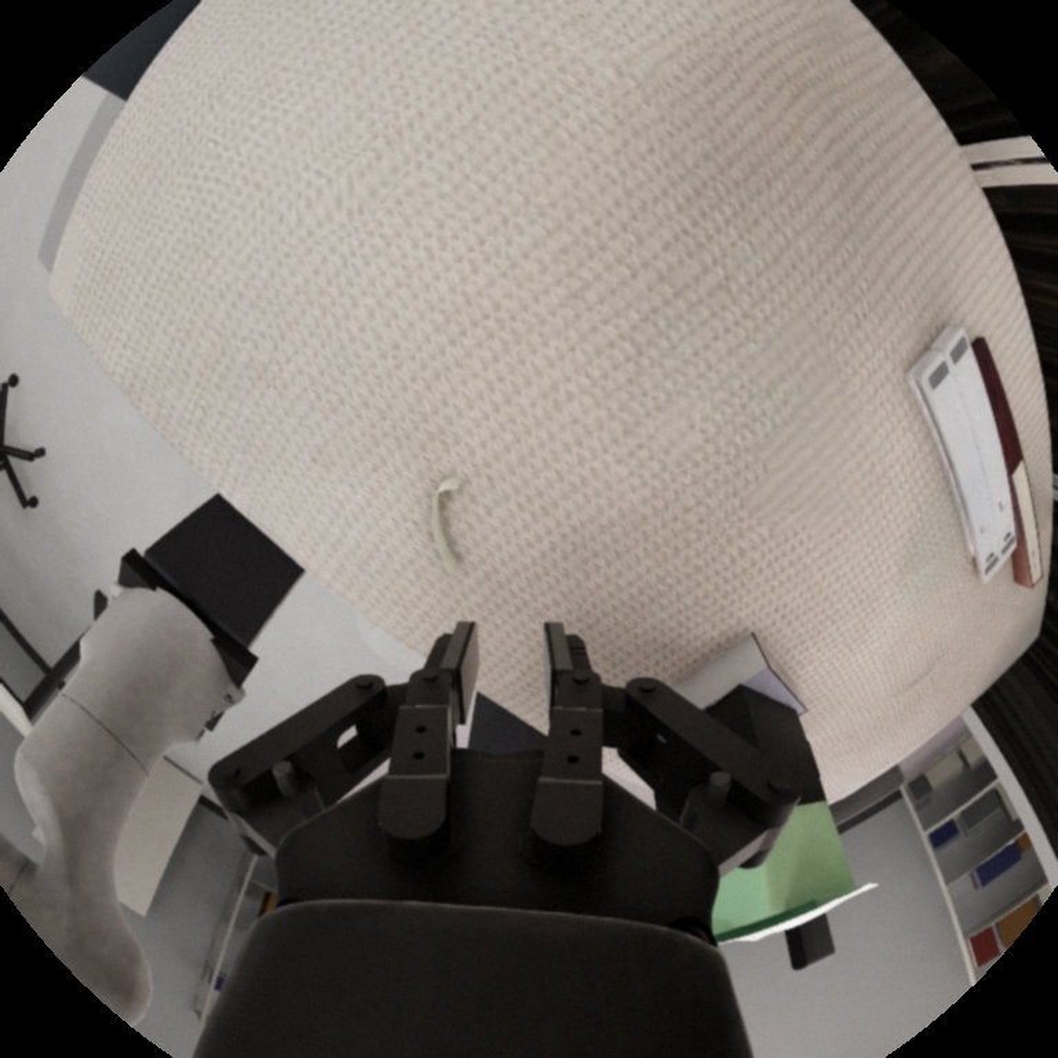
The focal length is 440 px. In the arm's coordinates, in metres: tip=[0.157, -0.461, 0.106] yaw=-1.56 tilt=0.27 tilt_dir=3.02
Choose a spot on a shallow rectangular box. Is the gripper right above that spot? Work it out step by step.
Shallow rectangular box: at (703, 685)
Going straight down, the gripper lands at: (525, 507)
Error right in the image ≈ 0.141 m
Error up in the image ≈ -0.143 m
Image right, in the arm's axes = (cos(yaw), sin(yaw)) = (cos(-1.56), sin(-1.56)) = (0.011, -1.000)
Image up, in the arm's axes = (-sin(yaw), cos(yaw)) = (1.000, 0.011)
Move = error right * image right + error up * image up = 0.141 * (0.011, -1.000) + (-0.143) * (1.000, 0.011) = (-0.141, -0.143) m
Target = tip + move = (0.157, -0.461) + (-0.141, -0.143) = (0.016, -0.604) m
Distance to move = sqrt((-0.141)^2 + (-0.143)^2) = 0.201 m
Lined up (within 0.02 m)? 0.201 >= 0.02, so no
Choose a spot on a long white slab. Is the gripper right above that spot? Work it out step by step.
Long white slab: at (982, 488)
Going straight down, the gripper lands at: (525, 507)
Error right in the image ≈ 0.374 m
Error up in the image ≈ 0.039 m
Image right, in the arm's axes = (cos(yaw), sin(yaw)) = (cos(-1.56), sin(-1.56)) = (0.011, -1.000)
Image up, in the arm's axes = (-sin(yaw), cos(yaw)) = (1.000, 0.011)
Move = error right * image right + error up * image up = 0.374 * (0.011, -1.000) + 0.039 * (1.000, 0.011) = (0.043, -0.374) m
Target = tip + move = (0.157, -0.461) + (0.043, -0.374) = (0.200, -0.835) m
Distance to move = sqrt(0.043^2 + (-0.374)^2) = 0.376 m
Lined up (within 0.02 m)? 0.376 >= 0.02, so no
